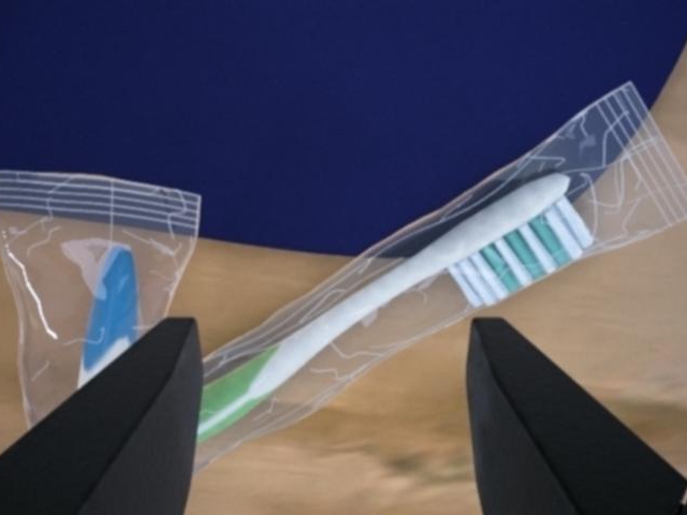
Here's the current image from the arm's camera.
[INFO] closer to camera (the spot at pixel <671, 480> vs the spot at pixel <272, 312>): the spot at pixel <671, 480>
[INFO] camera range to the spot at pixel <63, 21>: 15.0 cm
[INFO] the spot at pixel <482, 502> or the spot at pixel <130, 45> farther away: the spot at pixel <130, 45>
